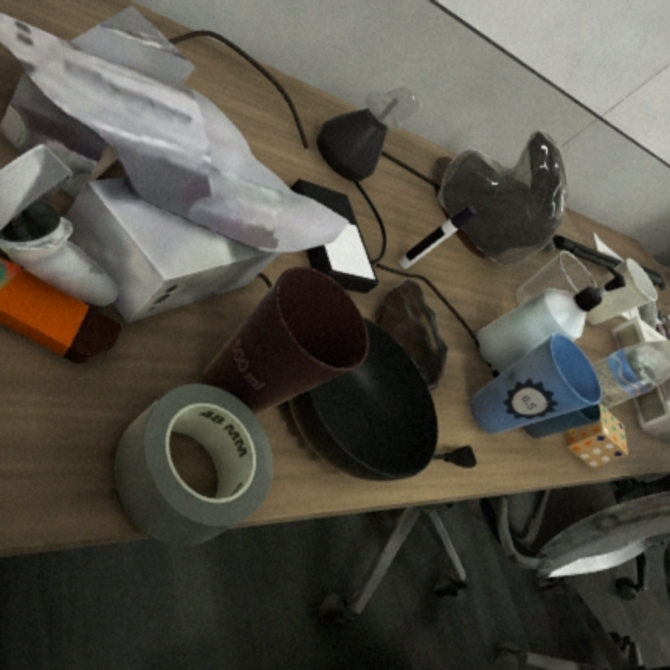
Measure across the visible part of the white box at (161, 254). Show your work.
Actual size ≈ 9.6 cm
Endpoints: (129, 322), (180, 218)
Size in pixels = √((180 − 129)² + (322 − 218)²) = 116 px
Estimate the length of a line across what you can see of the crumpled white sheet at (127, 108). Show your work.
Actual size ≈ 28.5 cm
Endpoints: (30, 24), (293, 252)
Size in pixels = √((293 − 30)² + (252 − 24)²) = 348 px
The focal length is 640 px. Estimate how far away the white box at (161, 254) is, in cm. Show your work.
Distance from the camera = focal length × actual size / size in pixels = 640 × 9.6 / 116 = 53.0 cm
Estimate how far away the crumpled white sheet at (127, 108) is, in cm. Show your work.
Distance from the camera = focal length × actual size / size in pixels = 640 × 28.5 / 348 = 52.4 cm
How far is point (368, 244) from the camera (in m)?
0.843
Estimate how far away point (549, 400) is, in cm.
71.4
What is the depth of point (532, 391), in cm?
72.2
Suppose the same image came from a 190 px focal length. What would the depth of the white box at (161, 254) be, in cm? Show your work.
Distance from the camera = focal length × actual size / size in pixels = 190 × 9.6 / 116 = 15.7 cm
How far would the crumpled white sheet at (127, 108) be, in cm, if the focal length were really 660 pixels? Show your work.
Distance from the camera = focal length × actual size / size in pixels = 660 × 28.5 / 348 = 54.1 cm
